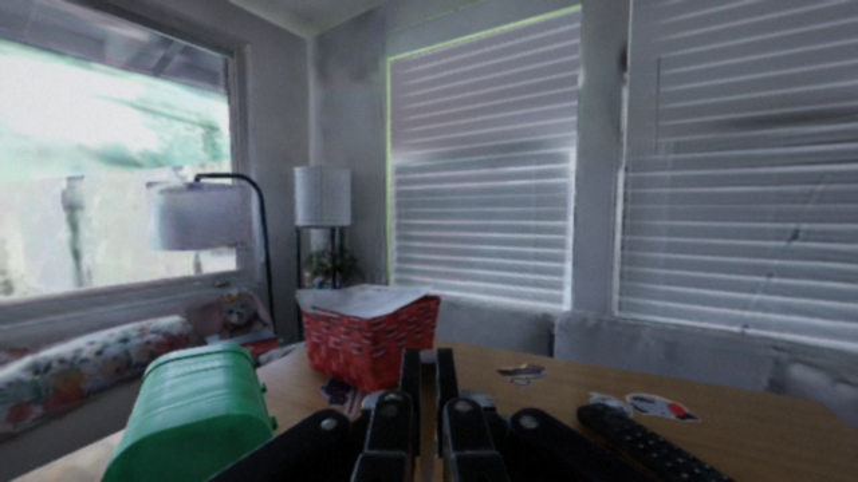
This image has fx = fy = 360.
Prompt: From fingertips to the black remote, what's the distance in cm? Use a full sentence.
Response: The black remote lies roughly 23 centimetres from the fingertips.

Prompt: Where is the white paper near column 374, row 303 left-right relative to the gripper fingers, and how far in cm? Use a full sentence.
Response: Compared with the fingertips, the white paper sits off to the side by 7 centimetres left.

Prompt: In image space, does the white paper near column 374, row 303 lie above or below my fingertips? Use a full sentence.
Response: In the photo, the white paper near column 374, row 303 is above the fingertips.

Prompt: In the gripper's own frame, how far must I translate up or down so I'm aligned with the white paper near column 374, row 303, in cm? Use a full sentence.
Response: The up/down move of the end effector in its own frame that lines it up with the white paper near column 374, row 303 is 8 centimetres down.

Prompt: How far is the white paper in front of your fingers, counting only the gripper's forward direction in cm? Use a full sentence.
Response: The white paper lies ahead of the gripper tips, along the gripper axis, by 29 centimetres.

